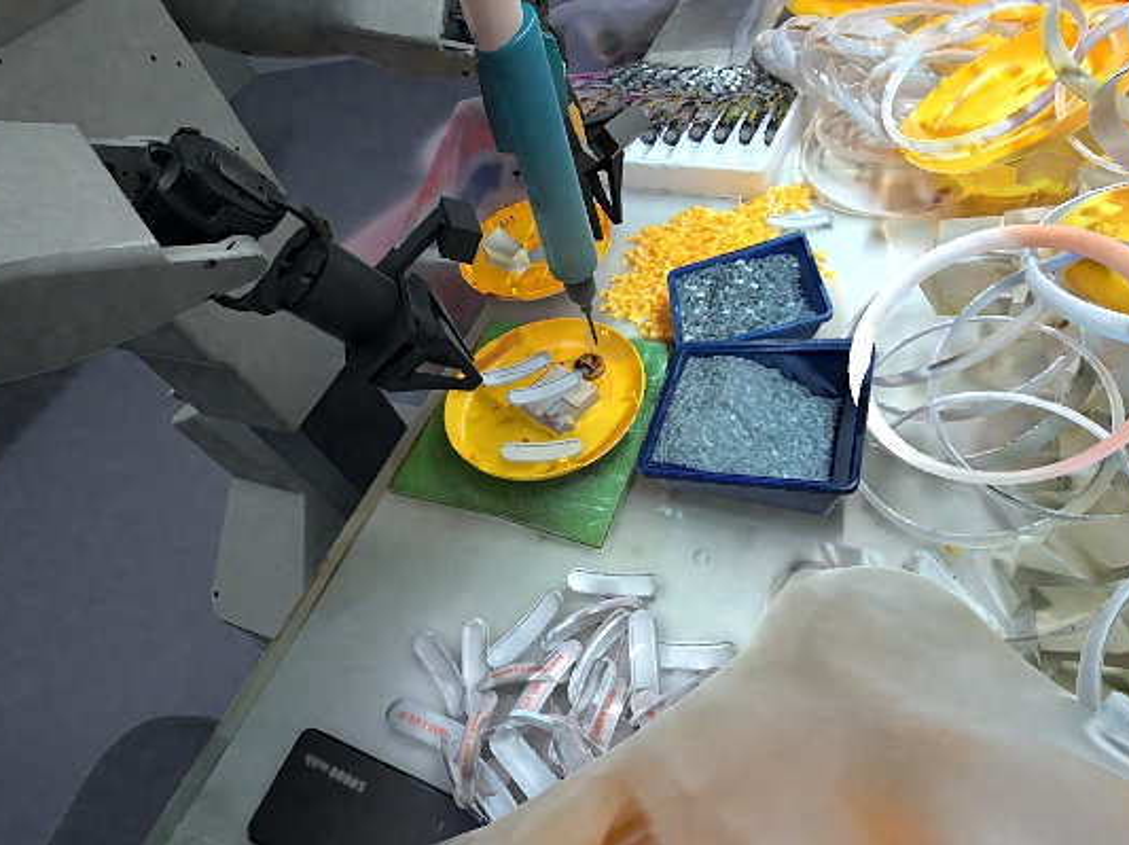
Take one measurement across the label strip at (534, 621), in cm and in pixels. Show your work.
Physical size ≈ 7.3 cm
Edges: (491, 667), (561, 594)
Size in pixels = √((561 - 491)² + (667 - 594)²) = 101 px
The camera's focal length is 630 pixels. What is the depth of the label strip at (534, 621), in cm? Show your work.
Depth = focal length × physical size / size in pixels = 630 × 7.3 / 101 = 45.5 cm
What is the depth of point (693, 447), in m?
0.505
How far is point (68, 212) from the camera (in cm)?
29.9
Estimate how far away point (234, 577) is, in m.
1.048
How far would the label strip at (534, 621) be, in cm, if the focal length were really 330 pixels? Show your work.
Depth = focal length × physical size / size in pixels = 330 × 7.3 / 101 = 23.9 cm
